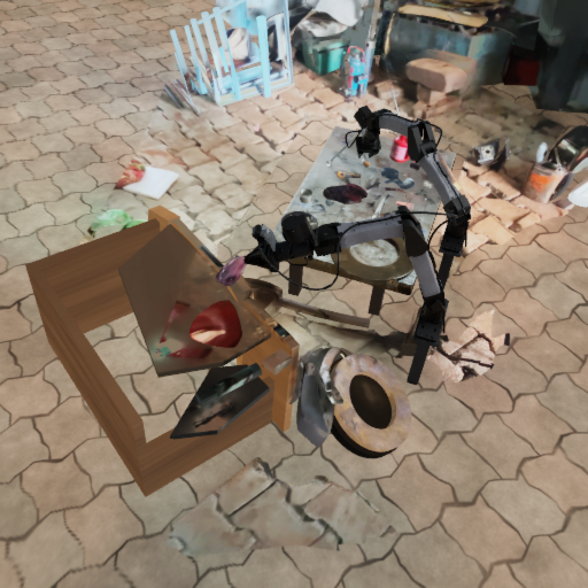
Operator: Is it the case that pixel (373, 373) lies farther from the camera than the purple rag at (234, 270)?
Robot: Yes.
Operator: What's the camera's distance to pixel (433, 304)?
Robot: Roughly 192cm.
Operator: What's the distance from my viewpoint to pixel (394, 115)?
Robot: Roughly 236cm.
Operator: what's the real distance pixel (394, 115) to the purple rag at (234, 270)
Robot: Roughly 99cm.
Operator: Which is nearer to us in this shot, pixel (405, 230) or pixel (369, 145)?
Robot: Pixel (405, 230).
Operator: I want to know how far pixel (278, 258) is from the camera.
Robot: Roughly 177cm.
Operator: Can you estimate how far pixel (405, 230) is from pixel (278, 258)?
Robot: Roughly 37cm.
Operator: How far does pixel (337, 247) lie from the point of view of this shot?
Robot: Roughly 174cm.
